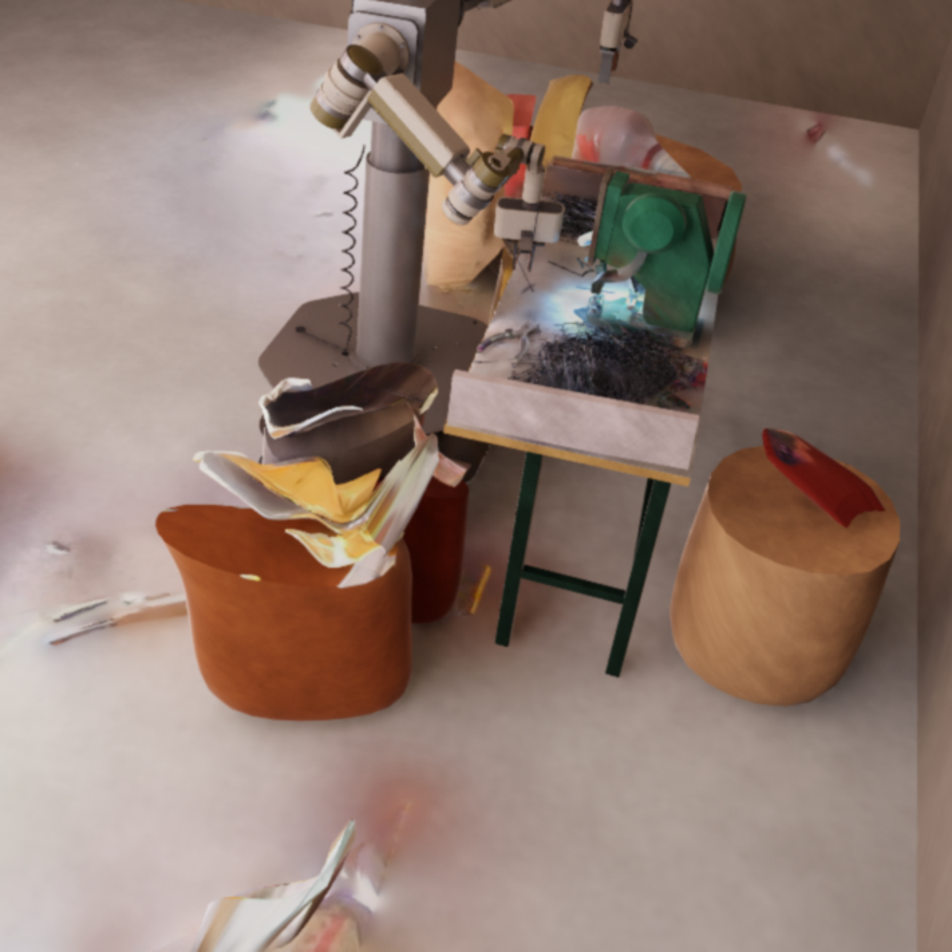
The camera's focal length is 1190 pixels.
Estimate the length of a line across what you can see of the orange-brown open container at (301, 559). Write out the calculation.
Physical size ≈ 59.2 cm
Opposite edges: (294, 459), (314, 720)
Size in pixels = sqrt((314 - 294)^2 + (720 - 459)^2) = 262 px
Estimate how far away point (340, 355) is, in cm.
322.2
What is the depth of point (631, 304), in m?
2.765
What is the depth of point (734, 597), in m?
2.627
